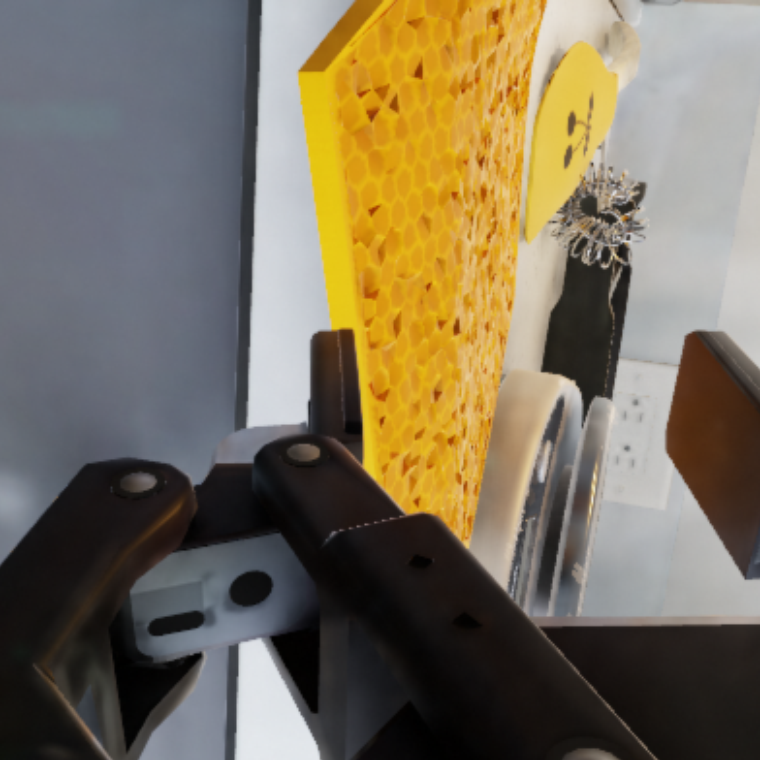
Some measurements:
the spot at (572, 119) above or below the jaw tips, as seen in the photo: above
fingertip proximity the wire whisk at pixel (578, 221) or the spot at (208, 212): spot at (208, 212)
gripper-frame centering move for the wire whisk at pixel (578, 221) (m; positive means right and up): (0.080, -0.057)
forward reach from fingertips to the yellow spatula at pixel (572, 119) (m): 0.253
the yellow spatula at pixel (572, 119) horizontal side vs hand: right
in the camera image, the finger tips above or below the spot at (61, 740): above
